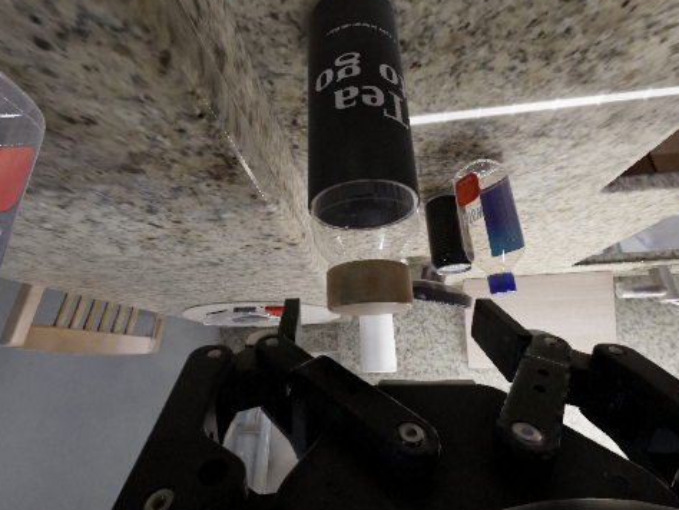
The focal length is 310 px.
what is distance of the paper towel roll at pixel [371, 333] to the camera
96.9 cm.
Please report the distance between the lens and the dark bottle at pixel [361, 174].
17.1 cm.
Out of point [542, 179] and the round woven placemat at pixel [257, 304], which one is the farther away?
The round woven placemat at pixel [257, 304].
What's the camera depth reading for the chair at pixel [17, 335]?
65.3 cm.
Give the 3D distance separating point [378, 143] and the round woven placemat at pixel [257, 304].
62.4 cm.
